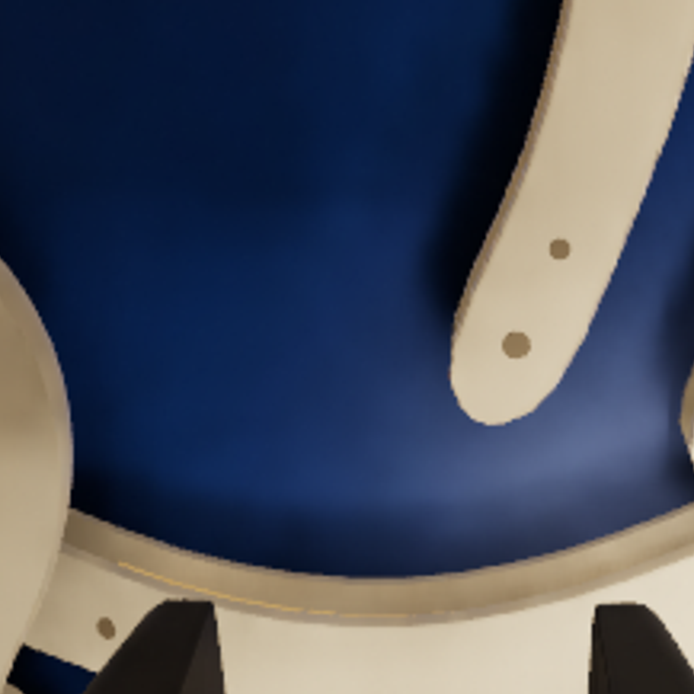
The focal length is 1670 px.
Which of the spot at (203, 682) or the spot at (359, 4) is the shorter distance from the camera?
spot at (203, 682)

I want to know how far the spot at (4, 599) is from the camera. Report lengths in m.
0.138

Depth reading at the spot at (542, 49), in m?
0.138

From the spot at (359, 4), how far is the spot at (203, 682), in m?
0.068

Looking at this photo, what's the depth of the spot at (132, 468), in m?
0.151

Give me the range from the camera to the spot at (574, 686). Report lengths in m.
0.143

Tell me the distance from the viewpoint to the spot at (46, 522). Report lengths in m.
0.134

